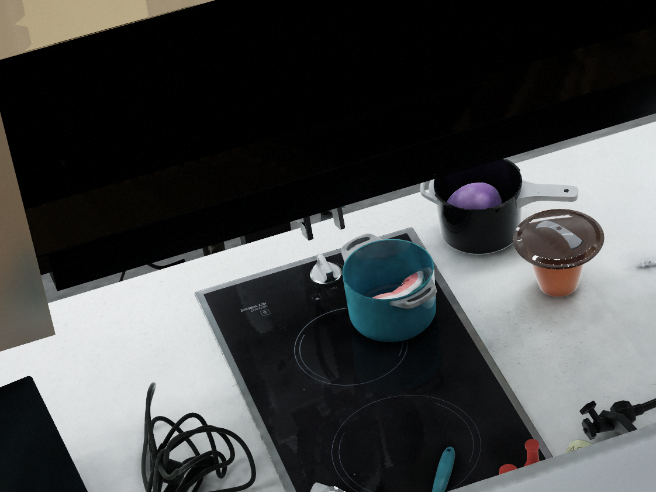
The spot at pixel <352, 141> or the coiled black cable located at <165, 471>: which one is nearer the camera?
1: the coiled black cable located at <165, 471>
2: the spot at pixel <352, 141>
2
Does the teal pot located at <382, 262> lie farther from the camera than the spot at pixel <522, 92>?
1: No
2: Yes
2
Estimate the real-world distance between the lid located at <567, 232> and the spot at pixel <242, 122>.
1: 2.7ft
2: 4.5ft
1
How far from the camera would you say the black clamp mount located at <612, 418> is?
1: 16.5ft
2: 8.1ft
2
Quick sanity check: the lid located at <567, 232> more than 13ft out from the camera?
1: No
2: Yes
1
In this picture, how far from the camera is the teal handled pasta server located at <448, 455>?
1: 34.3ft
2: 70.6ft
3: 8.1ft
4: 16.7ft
3
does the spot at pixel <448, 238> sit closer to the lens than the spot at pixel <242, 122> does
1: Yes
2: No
2
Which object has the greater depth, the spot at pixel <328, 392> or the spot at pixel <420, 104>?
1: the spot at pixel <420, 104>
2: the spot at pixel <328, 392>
2
